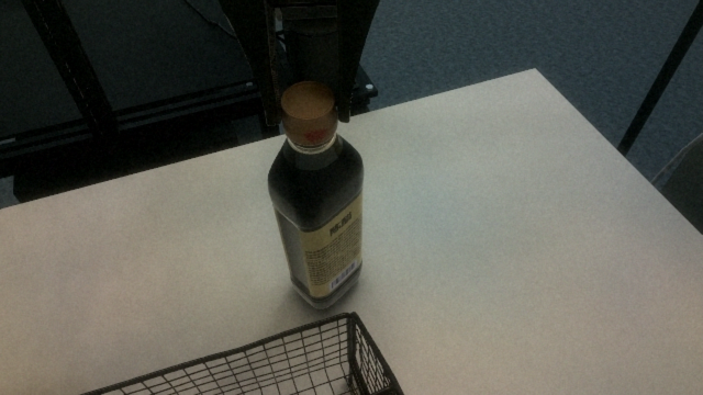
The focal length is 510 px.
the dark vinegar bottle at (310, 202) camera depth:
32.9 cm
the surface at (145, 346) distance from lens:
45.6 cm
Euclidean distance the dark vinegar bottle at (310, 202) to the black wire rack at (361, 383):
15.7 cm
farther from viewpoint the surface at (430, 227) vs the black wire rack at (361, 383):
the surface at (430, 227)
lens-to-surface at (680, 307) distance:
47.9 cm
measured depth of the surface at (431, 74):
193.2 cm
proximity winner the surface at (445, 244) vs the surface at (328, 387):
the surface at (328, 387)
the surface at (390, 288) observed depth:
49.3 cm
